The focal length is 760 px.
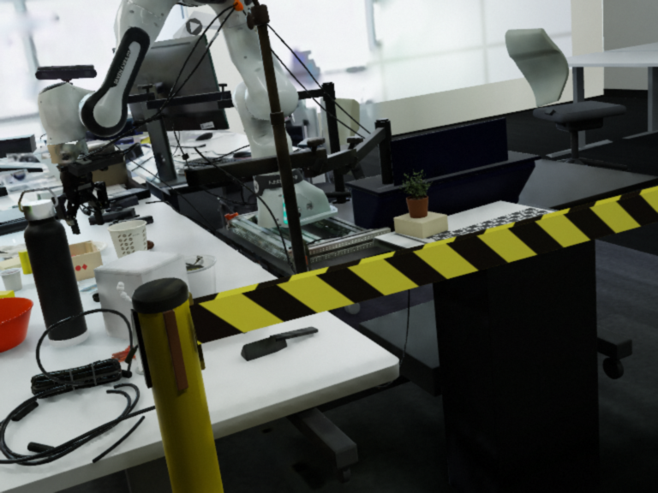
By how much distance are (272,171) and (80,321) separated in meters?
0.454

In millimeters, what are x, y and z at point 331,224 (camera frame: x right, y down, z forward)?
(6, -60, 2087)

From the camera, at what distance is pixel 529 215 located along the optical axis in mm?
1892

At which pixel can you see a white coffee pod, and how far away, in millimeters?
(15, 281), 1780 millimeters

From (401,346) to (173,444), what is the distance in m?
1.475

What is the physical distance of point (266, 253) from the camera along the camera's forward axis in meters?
1.998

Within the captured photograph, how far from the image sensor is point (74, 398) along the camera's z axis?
1195mm

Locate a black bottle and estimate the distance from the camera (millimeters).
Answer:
[61,299], 1380 millimeters

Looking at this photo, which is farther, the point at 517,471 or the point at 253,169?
the point at 517,471

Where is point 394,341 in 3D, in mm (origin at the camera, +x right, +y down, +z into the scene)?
(201, 294, 2341)

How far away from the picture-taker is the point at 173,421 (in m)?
0.877

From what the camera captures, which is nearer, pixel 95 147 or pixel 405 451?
pixel 405 451

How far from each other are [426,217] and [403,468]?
2.787ft

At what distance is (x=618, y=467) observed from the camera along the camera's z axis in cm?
214.4

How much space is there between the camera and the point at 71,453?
40.60 inches

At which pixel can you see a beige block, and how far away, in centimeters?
(415, 225), 181.0 centimeters

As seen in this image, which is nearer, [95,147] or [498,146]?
[498,146]

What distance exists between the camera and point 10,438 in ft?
3.582

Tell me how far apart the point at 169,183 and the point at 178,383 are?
6.928 ft

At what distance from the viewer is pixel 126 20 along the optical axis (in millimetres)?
1752
